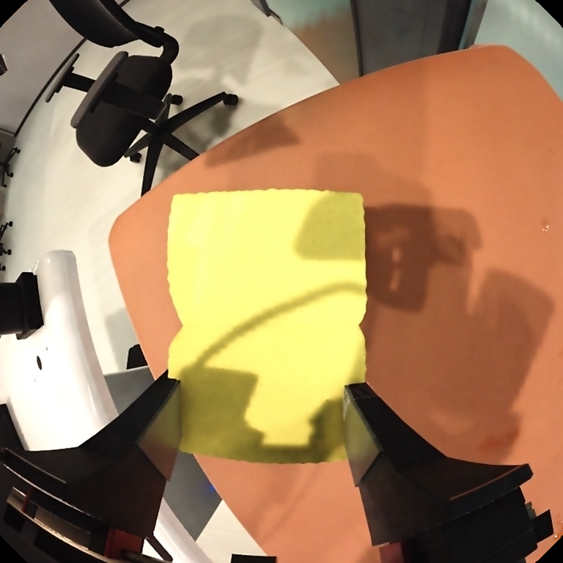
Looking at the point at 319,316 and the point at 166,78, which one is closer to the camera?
the point at 319,316

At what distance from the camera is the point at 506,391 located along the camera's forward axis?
0.123 metres

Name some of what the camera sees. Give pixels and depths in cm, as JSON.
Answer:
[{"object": "black chair", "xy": [136, 81], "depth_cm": 55.8}]

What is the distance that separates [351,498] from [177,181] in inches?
11.79

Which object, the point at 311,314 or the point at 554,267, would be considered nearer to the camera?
the point at 311,314

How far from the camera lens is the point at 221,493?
0.189 metres

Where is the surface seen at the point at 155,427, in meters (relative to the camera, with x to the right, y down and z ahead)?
(-0.039, 0.046, 0.066)

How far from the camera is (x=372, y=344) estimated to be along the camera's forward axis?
15.3 cm

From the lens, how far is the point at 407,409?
0.146m

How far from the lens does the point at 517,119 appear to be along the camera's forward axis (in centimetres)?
11.4

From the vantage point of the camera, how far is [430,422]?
140 mm

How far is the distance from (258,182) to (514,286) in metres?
0.191

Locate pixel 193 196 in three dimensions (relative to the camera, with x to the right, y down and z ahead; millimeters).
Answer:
(-32, -31, 88)

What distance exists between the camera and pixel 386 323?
151mm

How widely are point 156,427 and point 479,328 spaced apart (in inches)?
7.06

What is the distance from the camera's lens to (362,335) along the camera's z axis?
0.282 feet

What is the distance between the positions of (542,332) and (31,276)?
0.483m

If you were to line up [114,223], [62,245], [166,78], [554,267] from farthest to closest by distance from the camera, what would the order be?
[62,245], [166,78], [114,223], [554,267]
